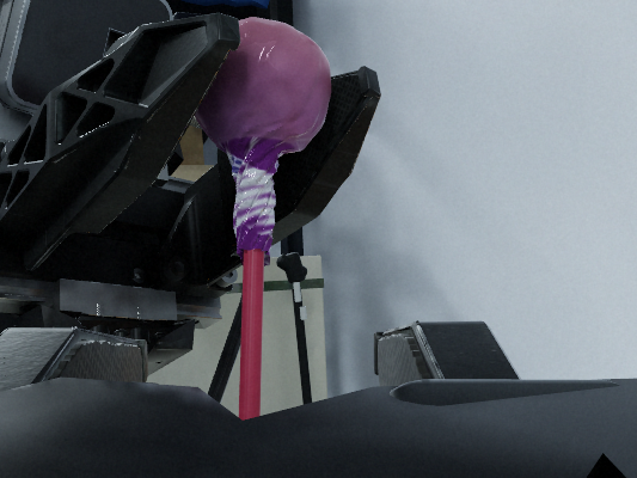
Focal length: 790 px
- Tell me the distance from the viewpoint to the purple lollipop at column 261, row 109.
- The distance from the camera to the purple lollipop at column 261, row 109 is 5.4 inches.
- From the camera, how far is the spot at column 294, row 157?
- The spot at column 294, row 157 sits 6.3 inches from the camera.
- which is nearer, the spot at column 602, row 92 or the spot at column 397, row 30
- When the spot at column 602, row 92 and the spot at column 397, row 30 are compared by distance to the camera, the closer is the spot at column 602, row 92.
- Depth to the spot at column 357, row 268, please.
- The depth at the spot at column 357, row 268 is 62.0 inches.
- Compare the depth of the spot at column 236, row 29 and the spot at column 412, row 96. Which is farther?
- Between the spot at column 412, row 96 and the spot at column 236, row 29, the one that lies farther from the camera is the spot at column 412, row 96.
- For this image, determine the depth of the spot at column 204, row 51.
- The spot at column 204, row 51 is at a depth of 5.0 inches.
